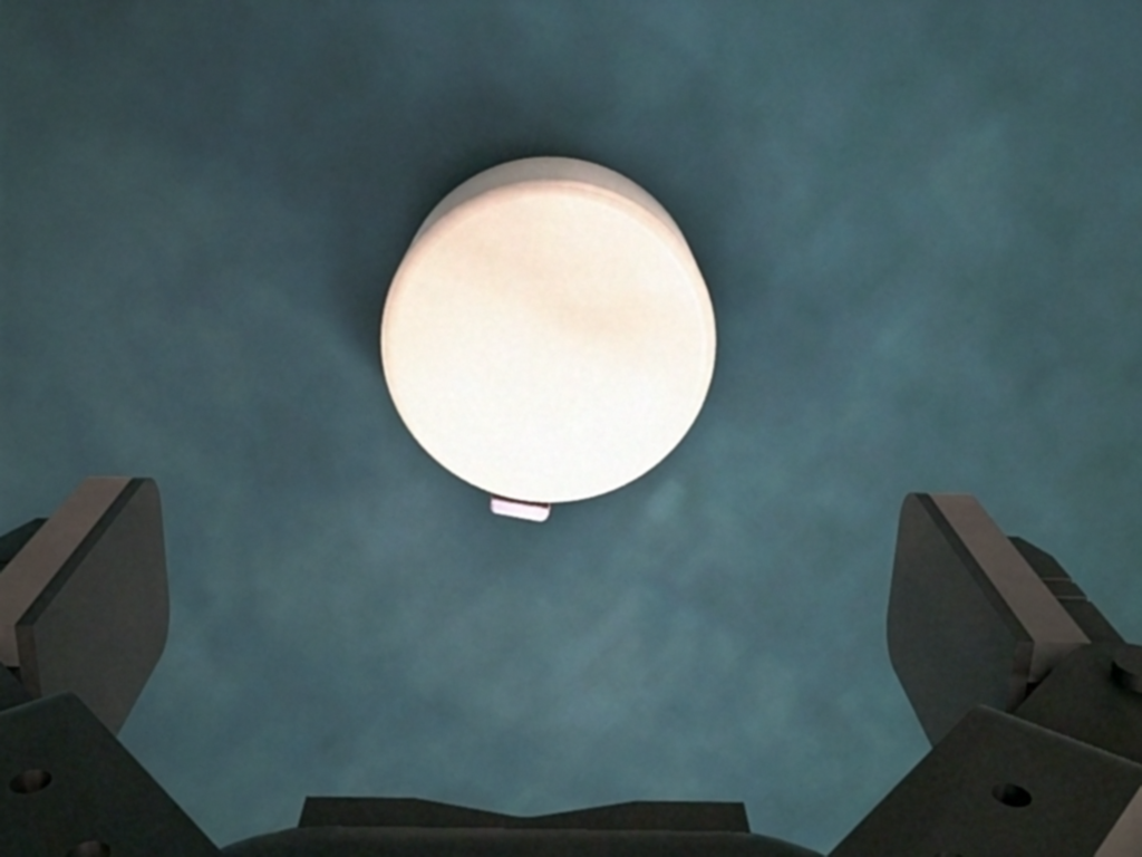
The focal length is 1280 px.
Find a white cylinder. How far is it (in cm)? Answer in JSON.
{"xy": [559, 382], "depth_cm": 20.8}
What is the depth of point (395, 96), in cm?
21.8
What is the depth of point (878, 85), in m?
0.218
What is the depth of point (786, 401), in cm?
23.8
